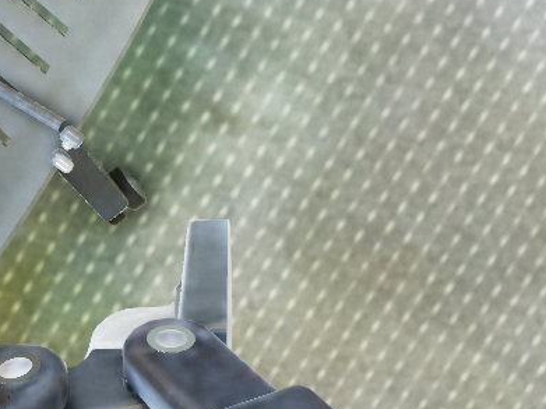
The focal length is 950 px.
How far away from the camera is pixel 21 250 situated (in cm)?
101.8

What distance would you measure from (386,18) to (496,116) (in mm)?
161

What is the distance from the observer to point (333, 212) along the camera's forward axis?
1.040 meters

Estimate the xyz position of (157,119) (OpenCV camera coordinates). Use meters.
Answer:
(-0.123, -0.090, 1.003)

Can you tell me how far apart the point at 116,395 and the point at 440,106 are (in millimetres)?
938

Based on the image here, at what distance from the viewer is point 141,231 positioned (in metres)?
1.025

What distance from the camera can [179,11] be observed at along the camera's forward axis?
0.983 meters

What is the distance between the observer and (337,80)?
101.2cm

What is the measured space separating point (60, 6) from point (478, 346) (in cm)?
68.9

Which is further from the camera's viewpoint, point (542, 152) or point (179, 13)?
point (542, 152)

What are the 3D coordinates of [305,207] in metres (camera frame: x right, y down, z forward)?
(0.035, 0.003, 1.036)

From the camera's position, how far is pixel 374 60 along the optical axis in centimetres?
101.1

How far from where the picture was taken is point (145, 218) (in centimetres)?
102.3

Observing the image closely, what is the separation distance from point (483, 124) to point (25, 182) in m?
0.600

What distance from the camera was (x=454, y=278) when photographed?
106.7 cm

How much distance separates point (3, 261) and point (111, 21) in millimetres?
528

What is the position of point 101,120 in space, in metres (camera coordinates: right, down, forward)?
(-0.182, -0.088, 0.998)

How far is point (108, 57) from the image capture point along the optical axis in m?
0.560

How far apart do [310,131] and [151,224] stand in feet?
0.648
